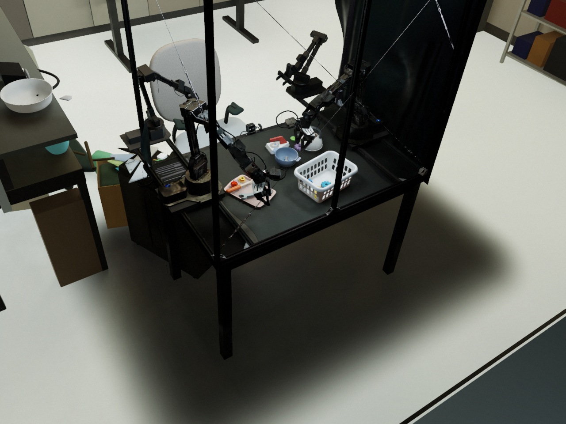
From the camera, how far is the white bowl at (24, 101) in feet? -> ~8.5 feet
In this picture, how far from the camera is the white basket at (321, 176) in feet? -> ~8.7 feet
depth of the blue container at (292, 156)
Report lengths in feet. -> ~9.0 feet
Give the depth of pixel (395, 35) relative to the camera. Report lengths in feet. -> ~8.5 feet
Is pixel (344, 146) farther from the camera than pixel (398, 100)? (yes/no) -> no
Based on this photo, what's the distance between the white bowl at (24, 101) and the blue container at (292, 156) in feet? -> ~4.4 feet
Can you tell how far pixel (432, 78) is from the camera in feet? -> ~8.0 feet
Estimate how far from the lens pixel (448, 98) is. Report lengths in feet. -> ~8.0 feet
